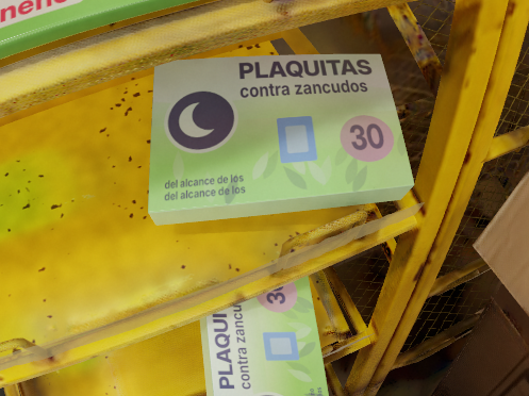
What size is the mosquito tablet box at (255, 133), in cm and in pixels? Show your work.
True size ≈ 12.7 cm
Endpoints: (150, 144), (398, 120)
Size in the image = √((398 - 150)² + (144 - 120)²) = 249 px
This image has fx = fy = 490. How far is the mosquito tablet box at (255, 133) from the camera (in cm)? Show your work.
Distance from the camera = focal length × true size / size in the image = 490 × 12.7 / 249 = 25.0 cm
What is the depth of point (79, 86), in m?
0.14
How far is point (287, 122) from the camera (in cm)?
24.1
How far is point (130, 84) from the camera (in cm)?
33.6
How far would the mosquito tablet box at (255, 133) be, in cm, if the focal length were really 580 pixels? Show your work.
Distance from the camera = focal length × true size / size in the image = 580 × 12.7 / 249 = 29.6 cm
